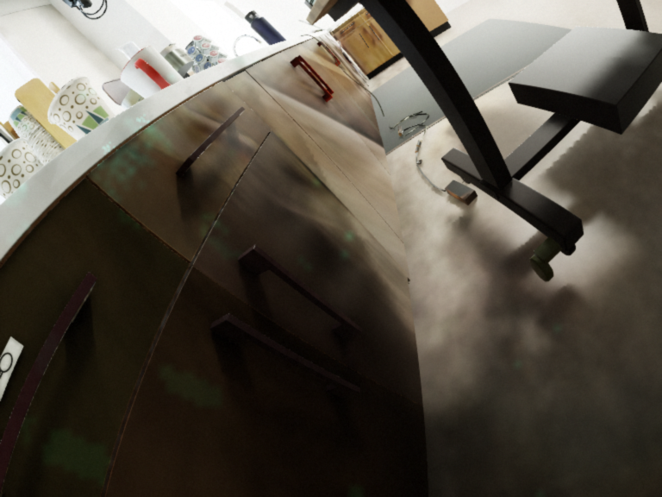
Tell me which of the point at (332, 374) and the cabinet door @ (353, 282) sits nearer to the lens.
Of the cabinet door @ (353, 282) and the point at (332, 374), the one nearer the lens is the point at (332, 374).
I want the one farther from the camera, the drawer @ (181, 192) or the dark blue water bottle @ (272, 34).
Ranking the drawer @ (181, 192) and the dark blue water bottle @ (272, 34) by depth, the farther comes out as the dark blue water bottle.
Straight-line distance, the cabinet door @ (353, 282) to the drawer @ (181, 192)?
The actual distance between the cabinet door @ (353, 282) and the drawer @ (181, 192) is close to 36 cm.
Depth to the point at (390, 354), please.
Seen from the camera, the point at (390, 354) lies at a depth of 57 cm.
